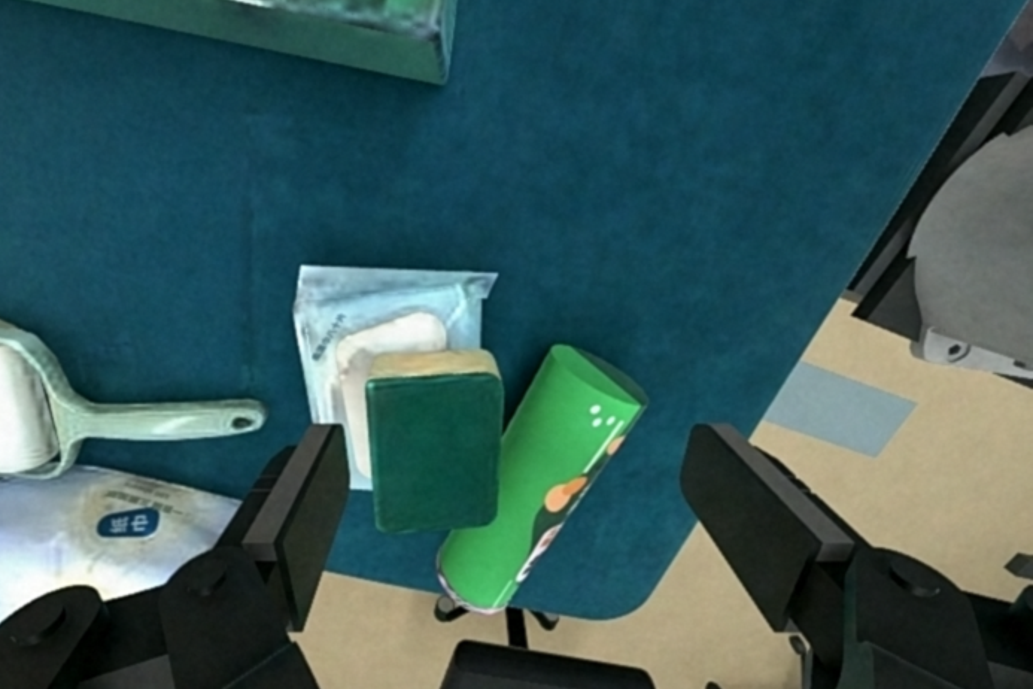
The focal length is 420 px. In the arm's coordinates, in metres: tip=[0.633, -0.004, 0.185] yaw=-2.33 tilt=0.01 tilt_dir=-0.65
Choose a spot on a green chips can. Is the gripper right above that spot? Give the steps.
Green chips can: pixel (568, 419)
Going straight down, the gripper lands at: (484, 291)
Gap right in the image ≈ 0.051 m
Gap up in the image ≈ -0.074 m
Image right, in the arm's axes = (cos(yaw), sin(yaw)) = (cos(-2.33), sin(-2.33)) = (-0.688, -0.725)
Image up, in the arm's axes = (-sin(yaw), cos(yaw)) = (0.725, -0.688)
Move = gap right × image right + gap up × image up = 0.051 × (-0.688, -0.725) + (-0.074) × (0.725, -0.688) = (-0.089, 0.014) m
Target = tip + move = (0.633, -0.004) + (-0.089, 0.014) = (0.544, 0.010) m
Distance to move = √((-0.089)² + 0.014²) = 0.090 m
Lined up (within 0.02 m)? 0.090 ≥ 0.02, so no
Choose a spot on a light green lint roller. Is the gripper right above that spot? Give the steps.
Light green lint roller: pixel (6, 413)
Going straight down, the gripper lands at: (484, 291)
Gap right in the image ≈ -0.321 m
Gap up in the image ≈ -0.088 m
Image right, in the arm's axes = (cos(yaw), sin(yaw)) = (cos(-2.33), sin(-2.33)) = (-0.688, -0.725)
Image up, in the arm's axes = (-sin(yaw), cos(yaw)) = (0.725, -0.688)
Move = gap right × image right + gap up × image up = -0.321 × (-0.688, -0.725) + (-0.088) × (0.725, -0.688) = (0.157, 0.293) m
Target = tip + move = (0.633, -0.004) + (0.157, 0.293) = (0.790, 0.289) m
Distance to move = √(0.157² + 0.293²) = 0.332 m
Lined up (within 0.02 m)? 0.332 ≥ 0.02, so no
